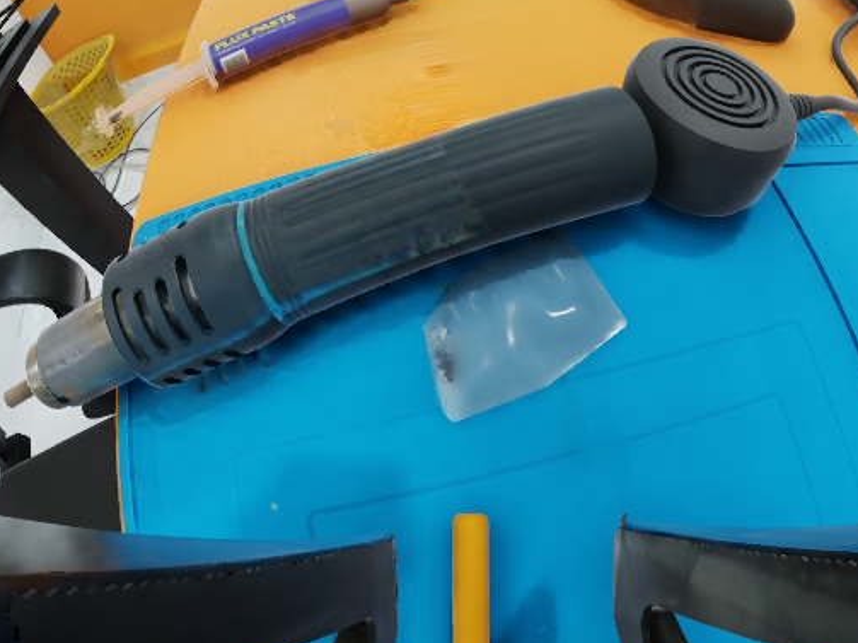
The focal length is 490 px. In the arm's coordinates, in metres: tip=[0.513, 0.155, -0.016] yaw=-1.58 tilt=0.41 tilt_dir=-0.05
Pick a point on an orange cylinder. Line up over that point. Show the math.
Orange cylinder: pixel (466, 548)
Going straight down, the gripper lands at: (502, 552)
Offset right in the image ≈ -0.008 m
Offset up in the image ≈ 0.001 m
Image right, in the arm's axes = (cos(yaw), sin(yaw)) = (cos(-1.58), sin(-1.58)) = (-0.009, -1.000)
Image up, in the arm's axes = (-sin(yaw), cos(yaw)) = (1.000, -0.009)
Move = offset right × image right + offset up × image up = -0.008 × (-0.009, -1.000) + 0.001 × (1.000, -0.009) = (0.001, 0.008) m
Goal = tip + move = (0.513, 0.155) + (0.001, 0.008) = (0.514, 0.163) m
Distance to move = √(0.001² + 0.008²) = 0.008 m
Lined up before the move (within 0.02 m)? 0.008 < 0.02, so yes
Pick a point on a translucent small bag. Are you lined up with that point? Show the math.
Translucent small bag: pixel (531, 289)
Going straight down, the gripper lands at: (502, 552)
Offset right in the image ≈ 0.007 m
Offset up in the image ≈ 0.066 m
Image right, in the arm's axes = (cos(yaw), sin(yaw)) = (cos(-1.58), sin(-1.58)) = (-0.009, -1.000)
Image up, in the arm's axes = (-sin(yaw), cos(yaw)) = (1.000, -0.009)
Move = offset right × image right + offset up × image up = 0.007 × (-0.009, -1.000) + 0.066 × (1.000, -0.009) = (0.066, -0.008) m
Goal = tip + move = (0.513, 0.155) + (0.066, -0.008) = (0.579, 0.147) m
Distance to move = √(0.066² + (-0.008)²) = 0.066 m
Lined up (within 0.02 m)? 0.066 ≥ 0.02, so no
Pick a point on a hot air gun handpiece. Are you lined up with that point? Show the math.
Hot air gun handpiece: pixel (461, 191)
Going straight down, the gripper lands at: (502, 552)
Offset right in the image ≈ -0.010 m
Offset up in the image ≈ 0.077 m
Image right, in the arm's axes = (cos(yaw), sin(yaw)) = (cos(-1.58), sin(-1.58)) = (-0.009, -1.000)
Image up, in the arm's axes = (-sin(yaw), cos(yaw)) = (1.000, -0.009)
Move = offset right × image right + offset up × image up = -0.010 × (-0.009, -1.000) + 0.077 × (1.000, -0.009) = (0.077, 0.009) m
Goal = tip + move = (0.513, 0.155) + (0.077, 0.009) = (0.590, 0.164) m
Distance to move = √(0.077² + 0.009²) = 0.078 m
Lined up (within 0.02 m)? 0.078 ≥ 0.02, so no
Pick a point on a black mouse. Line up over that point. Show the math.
Black mouse: pixel (749, 2)
Going straight down, the gripper lands at: (502, 552)
Offset right in the image ≈ 0.117 m
Offset up in the image ≈ 0.219 m
Image right, in the arm's axes = (cos(yaw), sin(yaw)) = (cos(-1.58), sin(-1.58)) = (-0.009, -1.000)
Image up, in the arm's axes = (-sin(yaw), cos(yaw)) = (1.000, -0.009)
Move = offset right × image right + offset up × image up = 0.117 × (-0.009, -1.000) + 0.219 × (1.000, -0.009) = (0.218, -0.119) m
Goal = tip + move = (0.513, 0.155) + (0.218, -0.119) = (0.731, 0.036) m
Distance to move = √(0.218² + (-0.119)²) = 0.248 m
Lined up before the move (within 0.02 m)? 0.248 ≥ 0.02, so no
